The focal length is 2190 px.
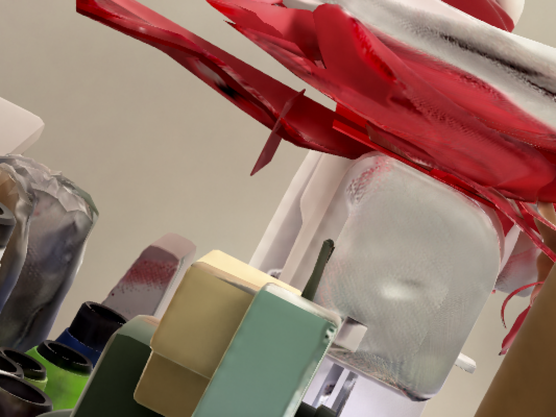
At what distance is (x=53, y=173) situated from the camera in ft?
3.558

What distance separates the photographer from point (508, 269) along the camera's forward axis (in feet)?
3.955

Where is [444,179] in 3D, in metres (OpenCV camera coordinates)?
(0.084, -0.015, 1.108)

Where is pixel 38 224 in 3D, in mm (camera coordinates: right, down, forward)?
(-114, 8, 1040)

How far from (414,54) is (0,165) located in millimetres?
221

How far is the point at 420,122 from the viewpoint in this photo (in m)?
1.090

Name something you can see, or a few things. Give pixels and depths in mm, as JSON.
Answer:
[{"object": "folded red fabric", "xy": [475, 150], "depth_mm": 1091}]

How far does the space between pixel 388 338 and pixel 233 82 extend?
0.162 meters

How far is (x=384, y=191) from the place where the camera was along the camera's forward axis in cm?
109.1

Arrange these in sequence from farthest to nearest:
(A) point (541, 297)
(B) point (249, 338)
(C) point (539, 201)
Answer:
(C) point (539, 201), (A) point (541, 297), (B) point (249, 338)

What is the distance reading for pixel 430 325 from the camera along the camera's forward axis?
1.094m

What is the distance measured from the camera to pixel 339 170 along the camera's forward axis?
113.7 centimetres

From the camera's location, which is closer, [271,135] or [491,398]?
[491,398]

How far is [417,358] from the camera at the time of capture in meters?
1.096

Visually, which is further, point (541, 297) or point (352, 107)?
point (352, 107)

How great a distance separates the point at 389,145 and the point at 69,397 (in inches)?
9.26

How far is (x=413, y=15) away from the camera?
1.102 meters

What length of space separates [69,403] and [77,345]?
1.93 inches
